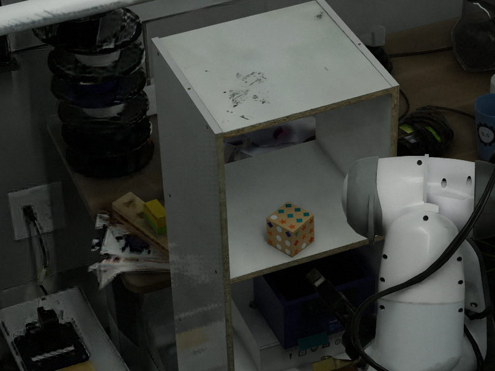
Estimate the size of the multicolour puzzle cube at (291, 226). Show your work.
True size ≈ 7.9 cm
Opposite edges: (278, 249), (302, 208)
Size in pixels = √((302 - 278)² + (249 - 208)²) = 48 px
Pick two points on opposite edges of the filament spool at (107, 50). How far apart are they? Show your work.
True size ≈ 19.2 cm
Opposite edges: (61, 77), (141, 31)
Size in pixels = √((141 - 61)² + (77 - 31)²) = 92 px
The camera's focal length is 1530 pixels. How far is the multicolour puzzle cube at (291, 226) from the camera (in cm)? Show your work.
Depth = focal length · true size / size in pixels = 1530 · 7.9 / 48 = 251.8 cm
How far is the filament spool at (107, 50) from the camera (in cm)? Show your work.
Depth = focal length · true size / size in pixels = 1530 · 19.2 / 92 = 319.3 cm
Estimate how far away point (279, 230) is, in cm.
253.3
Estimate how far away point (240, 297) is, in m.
2.815
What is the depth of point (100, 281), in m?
3.083
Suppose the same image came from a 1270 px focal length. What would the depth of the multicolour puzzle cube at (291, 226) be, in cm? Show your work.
Depth = focal length · true size / size in pixels = 1270 · 7.9 / 48 = 209.0 cm
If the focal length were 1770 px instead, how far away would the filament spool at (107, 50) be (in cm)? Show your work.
Depth = focal length · true size / size in pixels = 1770 · 19.2 / 92 = 369.4 cm
